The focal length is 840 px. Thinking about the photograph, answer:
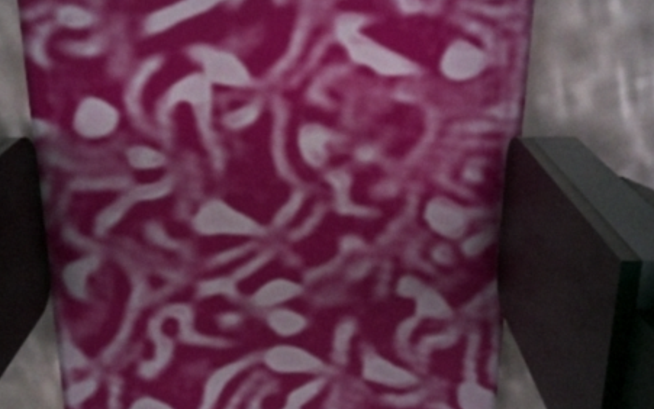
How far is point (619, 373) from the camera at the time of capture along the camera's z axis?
0.067 m

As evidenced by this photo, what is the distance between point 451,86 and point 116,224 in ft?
0.142

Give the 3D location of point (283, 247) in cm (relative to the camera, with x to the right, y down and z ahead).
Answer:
(-0.5, 0.5, 10.4)

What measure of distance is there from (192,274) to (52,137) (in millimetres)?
24

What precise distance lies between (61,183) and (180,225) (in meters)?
0.015

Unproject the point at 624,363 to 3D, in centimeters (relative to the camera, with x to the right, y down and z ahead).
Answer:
(2.3, 1.2, 6.6)

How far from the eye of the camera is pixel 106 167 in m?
0.099

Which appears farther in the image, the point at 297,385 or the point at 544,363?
the point at 297,385

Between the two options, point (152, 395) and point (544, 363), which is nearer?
point (544, 363)

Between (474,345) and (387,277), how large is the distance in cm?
1.5

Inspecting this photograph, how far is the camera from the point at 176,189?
101 mm

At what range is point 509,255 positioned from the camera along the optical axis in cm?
9.8

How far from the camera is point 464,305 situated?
4.20 inches

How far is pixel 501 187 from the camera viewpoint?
0.330ft

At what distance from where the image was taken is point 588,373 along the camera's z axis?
7.1 cm

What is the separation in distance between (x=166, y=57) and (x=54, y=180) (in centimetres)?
2.0

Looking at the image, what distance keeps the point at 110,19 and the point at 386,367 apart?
0.181ft

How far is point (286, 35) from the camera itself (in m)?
0.095

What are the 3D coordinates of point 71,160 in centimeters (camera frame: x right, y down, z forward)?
(-3.0, -0.5, 9.9)

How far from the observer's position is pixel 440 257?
10.4 cm
